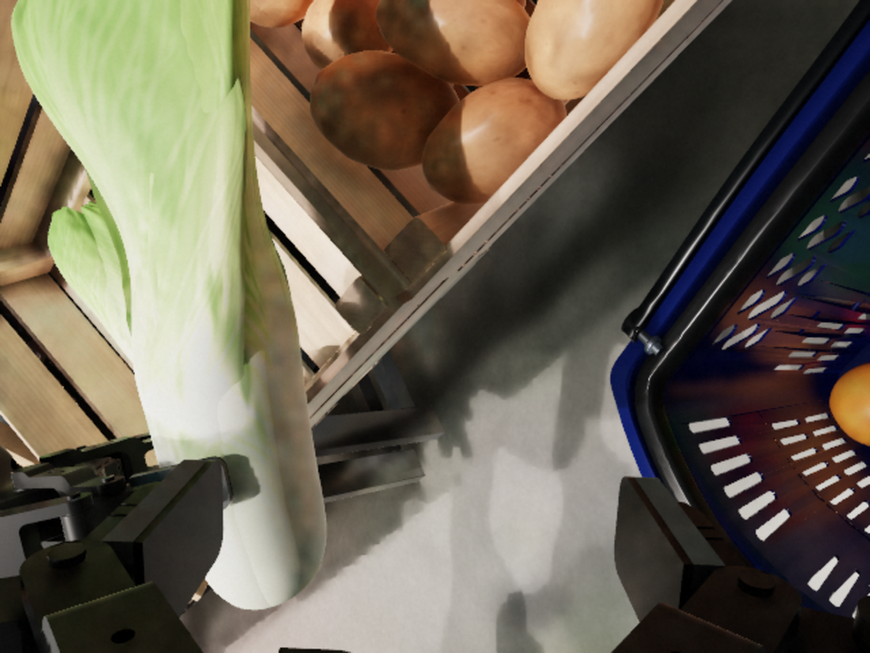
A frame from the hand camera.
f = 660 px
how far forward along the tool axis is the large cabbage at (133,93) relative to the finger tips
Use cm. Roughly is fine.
Around 14 cm forward.
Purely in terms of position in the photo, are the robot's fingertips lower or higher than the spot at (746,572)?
The robot's fingertips are higher in the photo.
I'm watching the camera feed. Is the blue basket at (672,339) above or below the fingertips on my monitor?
In the frame, the blue basket at (672,339) is above the fingertips.
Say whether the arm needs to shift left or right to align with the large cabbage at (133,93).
Pretty sure it's left.
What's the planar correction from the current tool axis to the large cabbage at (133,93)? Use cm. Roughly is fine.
Shift 12 cm left and 11 cm up.
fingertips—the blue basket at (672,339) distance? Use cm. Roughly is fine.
The gap is 32 cm.
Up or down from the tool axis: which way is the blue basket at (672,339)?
Go down.
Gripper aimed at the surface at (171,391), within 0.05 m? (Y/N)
N.
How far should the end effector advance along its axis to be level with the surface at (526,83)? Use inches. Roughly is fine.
9 in.
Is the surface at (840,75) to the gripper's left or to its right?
Right!
